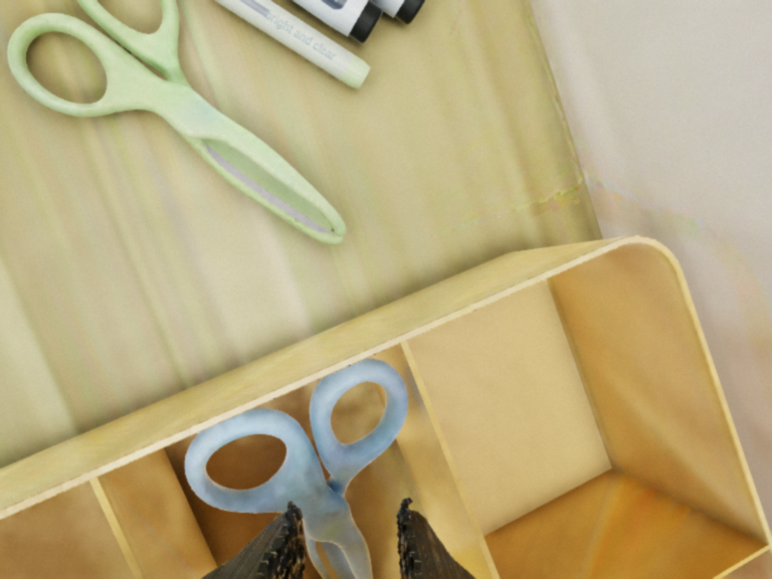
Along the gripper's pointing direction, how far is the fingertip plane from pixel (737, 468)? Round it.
3 centimetres
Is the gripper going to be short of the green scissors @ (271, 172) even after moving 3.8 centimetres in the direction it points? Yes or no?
Yes
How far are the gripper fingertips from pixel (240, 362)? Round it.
9 centimetres
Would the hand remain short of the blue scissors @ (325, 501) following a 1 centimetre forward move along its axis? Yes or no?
Yes
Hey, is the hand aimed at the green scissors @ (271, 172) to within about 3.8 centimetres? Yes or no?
No
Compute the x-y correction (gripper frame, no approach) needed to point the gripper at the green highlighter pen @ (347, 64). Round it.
Left: 1 centimetre, up: 11 centimetres
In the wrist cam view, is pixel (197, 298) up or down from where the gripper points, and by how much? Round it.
Up: 3 centimetres
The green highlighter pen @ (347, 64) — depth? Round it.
23 centimetres
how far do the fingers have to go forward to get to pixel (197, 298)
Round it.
8 centimetres
